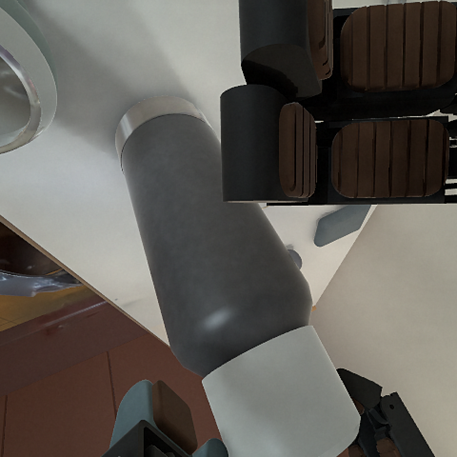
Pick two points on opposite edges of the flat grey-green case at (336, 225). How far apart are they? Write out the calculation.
True size ≈ 12.4 cm
Edge pixels: (314, 236), (369, 209)
Size in the image = √((369 - 314)² + (236 - 209)²) = 61 px
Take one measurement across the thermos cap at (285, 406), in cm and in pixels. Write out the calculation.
True size ≈ 6.4 cm
Edge pixels: (221, 438), (340, 379)
Size in the image = √((340 - 221)² + (438 - 379)²) = 133 px
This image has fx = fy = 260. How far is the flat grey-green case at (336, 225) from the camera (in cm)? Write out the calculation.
Distance from the camera = focal length · true size / size in the image = 260 · 12.4 / 61 = 52.9 cm
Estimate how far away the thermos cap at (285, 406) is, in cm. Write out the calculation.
Distance from the camera = focal length · true size / size in the image = 260 · 6.4 / 133 = 12.5 cm
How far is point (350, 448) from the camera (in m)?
0.157
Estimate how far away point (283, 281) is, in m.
0.135
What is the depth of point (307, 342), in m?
0.131
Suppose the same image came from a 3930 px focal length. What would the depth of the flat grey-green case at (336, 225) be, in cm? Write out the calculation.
Distance from the camera = focal length · true size / size in the image = 3930 · 12.4 / 61 = 798.9 cm
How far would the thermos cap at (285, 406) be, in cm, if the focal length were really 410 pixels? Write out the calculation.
Distance from the camera = focal length · true size / size in the image = 410 · 6.4 / 133 = 19.7 cm
